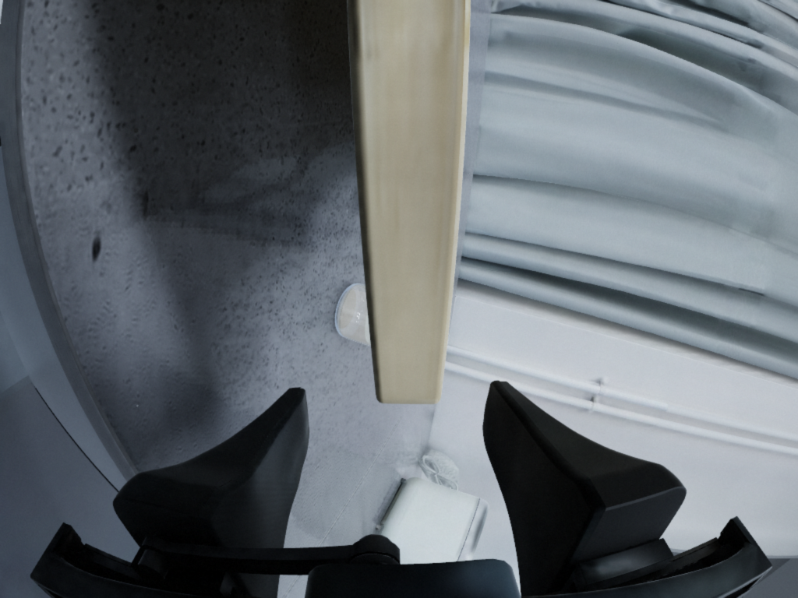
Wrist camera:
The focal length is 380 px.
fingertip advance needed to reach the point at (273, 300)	8.8 cm
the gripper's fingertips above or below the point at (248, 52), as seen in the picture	below
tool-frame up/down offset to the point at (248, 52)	up 13.5 cm
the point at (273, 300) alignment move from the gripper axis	left 7.0 cm, up 0.8 cm
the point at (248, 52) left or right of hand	left
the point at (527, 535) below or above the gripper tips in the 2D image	below
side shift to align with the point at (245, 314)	left 7.9 cm
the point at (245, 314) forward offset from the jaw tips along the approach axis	6.7 cm
